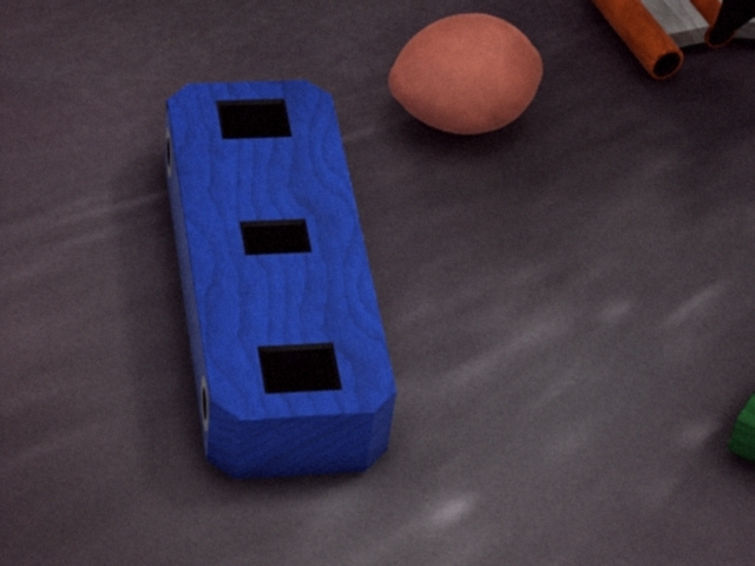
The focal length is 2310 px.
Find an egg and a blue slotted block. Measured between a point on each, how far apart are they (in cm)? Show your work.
Egg: pixel (445, 83), depth ≈ 78.9 cm
Blue slotted block: pixel (224, 150), depth ≈ 75.8 cm
Gap in the image plane ≈ 7.7 cm
Depth gap = 78.9 - 75.8 = 3.1 cm
Total distance = √(gap in the image plane² + depth gap²) = √(7.7² + 3.1²) = 8.3 cm
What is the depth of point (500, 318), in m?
0.757
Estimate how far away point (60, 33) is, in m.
0.835
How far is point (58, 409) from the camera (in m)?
0.711
